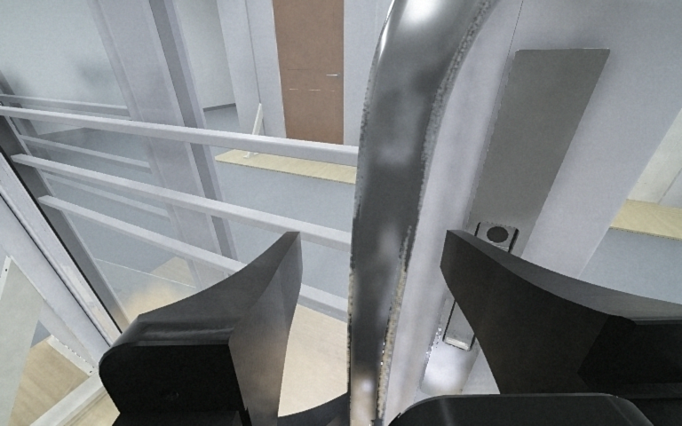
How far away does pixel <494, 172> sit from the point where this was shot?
roughly 11.3 centimeters
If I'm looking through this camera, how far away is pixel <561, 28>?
roughly 8.7 centimeters
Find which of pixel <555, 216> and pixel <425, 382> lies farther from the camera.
pixel <425, 382>
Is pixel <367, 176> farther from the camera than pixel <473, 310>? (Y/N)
N
